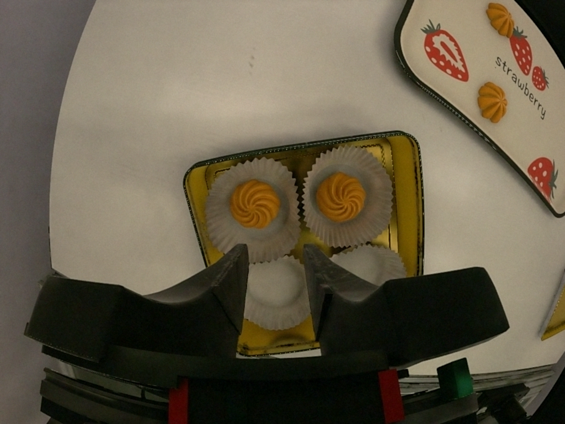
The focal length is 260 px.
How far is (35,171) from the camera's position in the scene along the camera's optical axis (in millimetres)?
232

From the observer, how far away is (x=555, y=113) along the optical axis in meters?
0.20

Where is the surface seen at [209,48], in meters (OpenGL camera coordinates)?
(-0.066, 0.147, -0.198)

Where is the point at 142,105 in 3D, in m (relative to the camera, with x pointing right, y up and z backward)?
(-0.133, 0.101, -0.210)

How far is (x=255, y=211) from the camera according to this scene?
0.691ft

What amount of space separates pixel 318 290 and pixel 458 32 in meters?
0.29

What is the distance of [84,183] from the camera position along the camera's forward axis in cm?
22.8

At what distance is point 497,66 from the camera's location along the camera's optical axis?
18.9 cm

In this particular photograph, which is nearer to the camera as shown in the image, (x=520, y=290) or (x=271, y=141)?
(x=271, y=141)

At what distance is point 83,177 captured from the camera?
227 millimetres

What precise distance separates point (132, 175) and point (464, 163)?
0.33 meters

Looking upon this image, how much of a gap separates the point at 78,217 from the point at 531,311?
2.210ft

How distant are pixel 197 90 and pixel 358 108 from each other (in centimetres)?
14.4

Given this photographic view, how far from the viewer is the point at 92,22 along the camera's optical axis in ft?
0.60

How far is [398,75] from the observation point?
203 mm

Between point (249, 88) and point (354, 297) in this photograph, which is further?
point (249, 88)

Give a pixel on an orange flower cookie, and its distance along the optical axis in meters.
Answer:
[492,97], 0.186 meters

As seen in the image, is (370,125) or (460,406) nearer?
(460,406)
